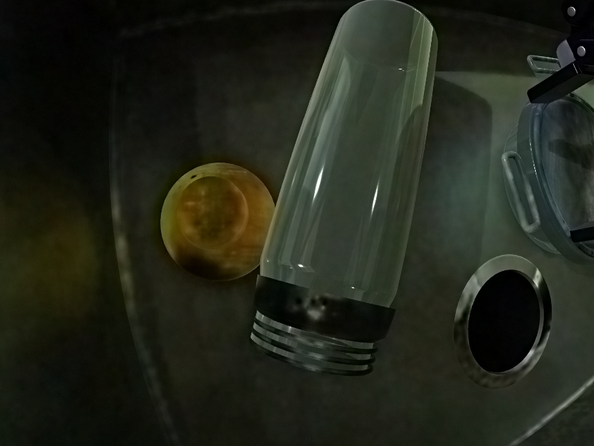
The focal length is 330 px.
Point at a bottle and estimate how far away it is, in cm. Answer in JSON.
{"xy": [369, 89], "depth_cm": 14.7}
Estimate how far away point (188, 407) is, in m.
0.157
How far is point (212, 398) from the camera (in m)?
0.162
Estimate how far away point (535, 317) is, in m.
0.235
